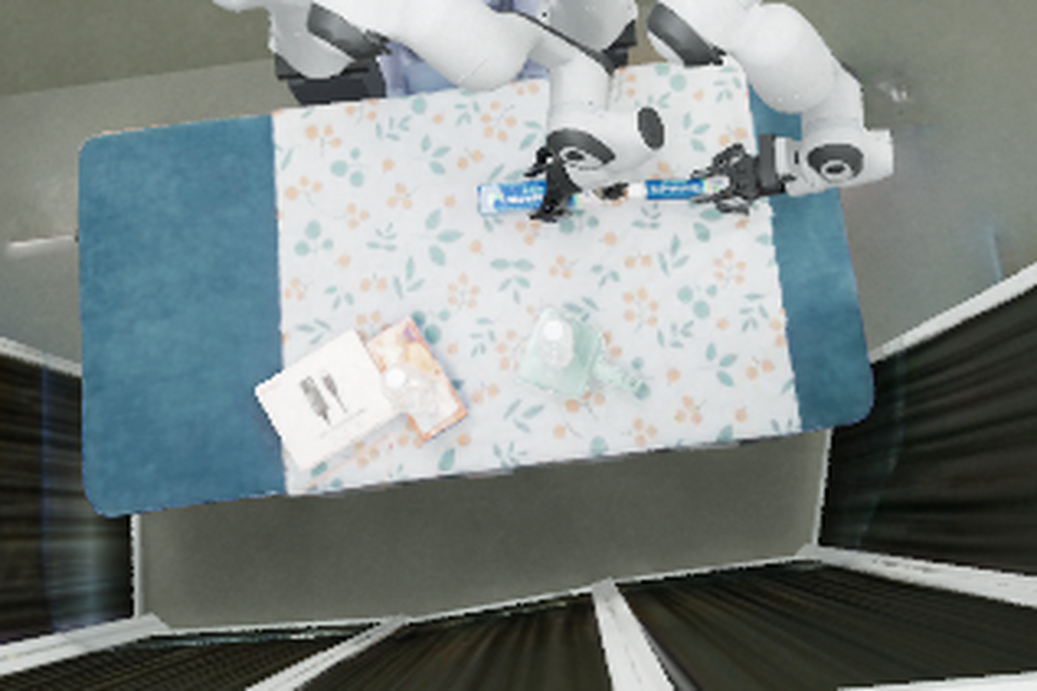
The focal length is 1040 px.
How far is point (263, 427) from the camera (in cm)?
180.6
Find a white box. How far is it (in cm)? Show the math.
Position in the image: (348, 410)
Opposite edges: (304, 360), (354, 441)
Apparent size = √((354 - 304)² + (441 - 360)²) = 95 px
Actual size ≈ 16.5 cm
Distance from the camera = focal length · actual size / apparent size = 1040 · 16.5 / 95 = 180.6 cm
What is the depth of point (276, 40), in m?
1.882
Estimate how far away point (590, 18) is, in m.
1.830
